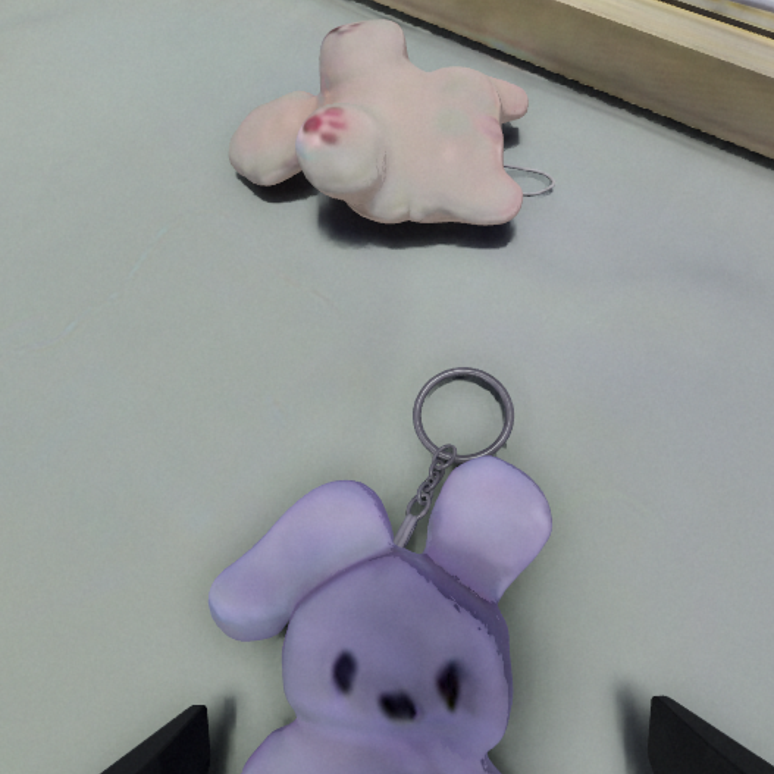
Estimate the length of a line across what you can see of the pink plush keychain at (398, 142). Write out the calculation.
Physical size ~ 5.5 cm
Endpoints: (374, 220), (421, 70)
Size in the image = sqrt((421 - 374)**2 + (220 - 70)**2) = 157 px
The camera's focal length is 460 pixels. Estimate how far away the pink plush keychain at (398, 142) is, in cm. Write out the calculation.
Distance from the camera = focal length * physical size / size in the image = 460 * 5.5 / 157 = 16.1 cm
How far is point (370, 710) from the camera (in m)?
0.084
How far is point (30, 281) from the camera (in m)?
0.158
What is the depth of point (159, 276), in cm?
15.9
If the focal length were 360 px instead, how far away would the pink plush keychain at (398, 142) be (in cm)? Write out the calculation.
Distance from the camera = focal length * physical size / size in the image = 360 * 5.5 / 157 = 12.6 cm
